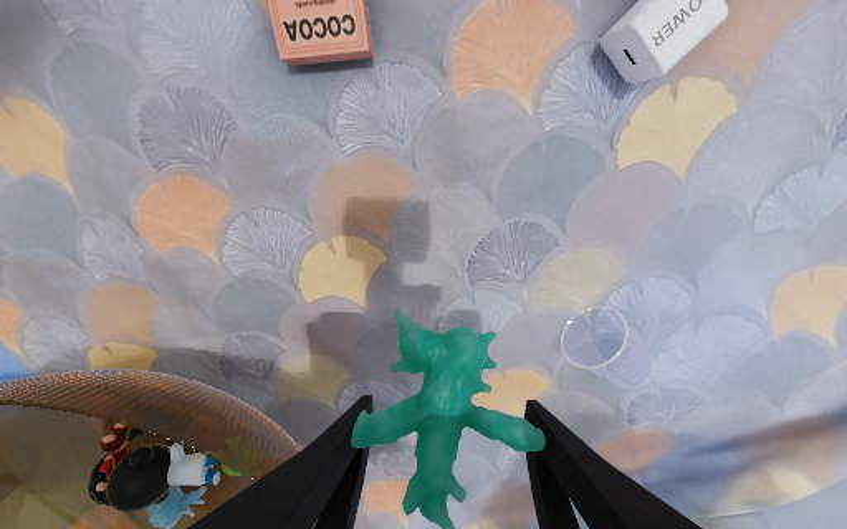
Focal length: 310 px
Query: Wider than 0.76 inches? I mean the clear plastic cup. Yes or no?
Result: Yes
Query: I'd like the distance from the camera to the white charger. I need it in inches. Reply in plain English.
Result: Close to 5.2 inches.
